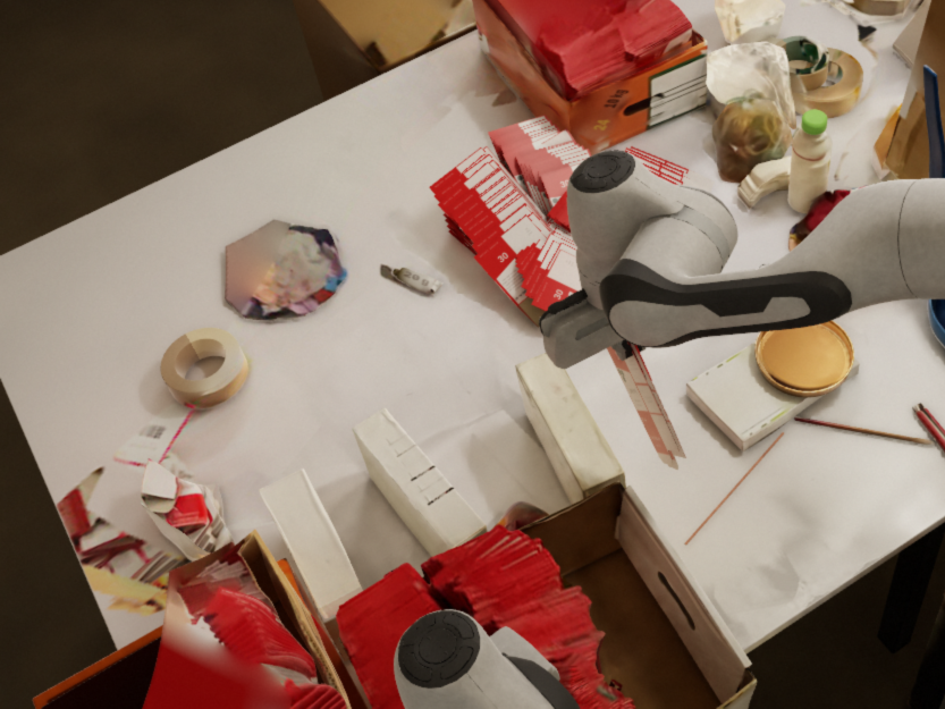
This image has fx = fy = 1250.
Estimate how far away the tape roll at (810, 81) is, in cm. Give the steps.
Real span ~ 10.5 cm
Opposite edges: (797, 36), (816, 89)
Span in the image = sqrt((816 - 797)**2 + (89 - 36)**2) = 56 px
Distance = focal length * real span / span in the image = 1250 * 10.5 / 56 = 234.4 cm
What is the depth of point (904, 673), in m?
2.511
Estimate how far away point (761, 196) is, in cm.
209.9
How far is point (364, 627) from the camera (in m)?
1.474
